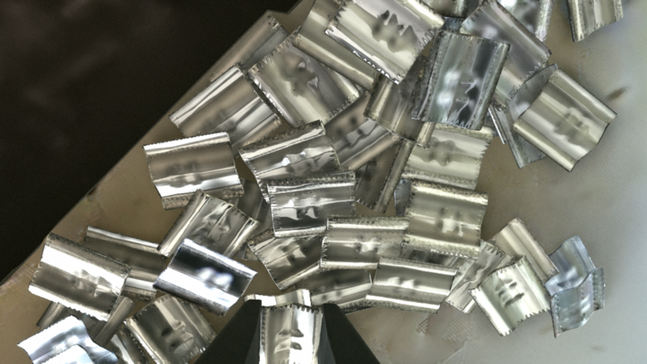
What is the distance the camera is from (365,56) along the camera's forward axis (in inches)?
4.09

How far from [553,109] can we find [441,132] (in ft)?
0.074

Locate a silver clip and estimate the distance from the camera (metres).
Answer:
[555, 133], 0.113 metres

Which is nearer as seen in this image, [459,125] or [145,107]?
[459,125]

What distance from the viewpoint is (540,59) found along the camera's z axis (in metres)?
0.108

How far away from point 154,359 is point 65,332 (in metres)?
0.020

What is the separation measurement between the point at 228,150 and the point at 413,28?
0.043m

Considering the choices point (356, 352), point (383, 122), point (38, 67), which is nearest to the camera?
point (356, 352)

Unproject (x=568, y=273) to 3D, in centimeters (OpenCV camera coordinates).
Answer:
(5.9, 2.2, 13.3)

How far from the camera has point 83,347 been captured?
0.118m

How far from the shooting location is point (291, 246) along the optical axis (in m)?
0.121

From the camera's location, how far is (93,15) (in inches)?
5.04

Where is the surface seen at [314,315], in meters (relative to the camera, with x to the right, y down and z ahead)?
(-0.002, 0.027, 0.109)

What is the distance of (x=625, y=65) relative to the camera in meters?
0.118

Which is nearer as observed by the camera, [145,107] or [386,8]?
[386,8]

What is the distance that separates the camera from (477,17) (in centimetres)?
10.5

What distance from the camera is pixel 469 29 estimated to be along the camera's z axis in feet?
0.349

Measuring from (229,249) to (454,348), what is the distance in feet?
0.208
